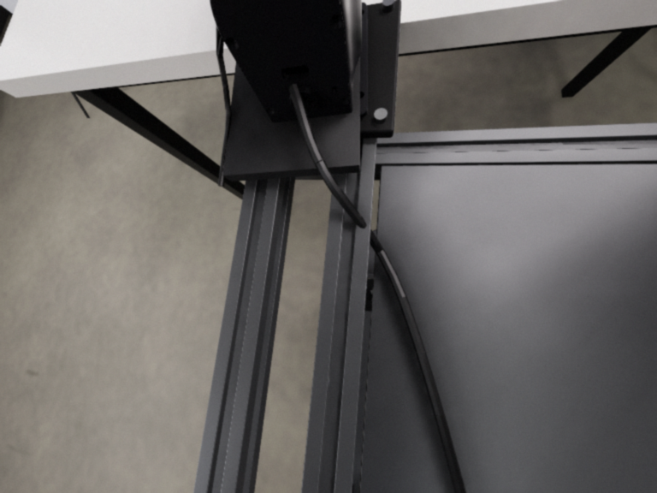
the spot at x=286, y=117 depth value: 5.5 inches
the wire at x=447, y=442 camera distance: 4.6 inches
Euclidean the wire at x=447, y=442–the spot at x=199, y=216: 50.3 inches
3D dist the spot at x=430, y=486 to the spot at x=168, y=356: 50.8 inches
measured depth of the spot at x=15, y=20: 11.5 inches
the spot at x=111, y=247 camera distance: 45.8 inches
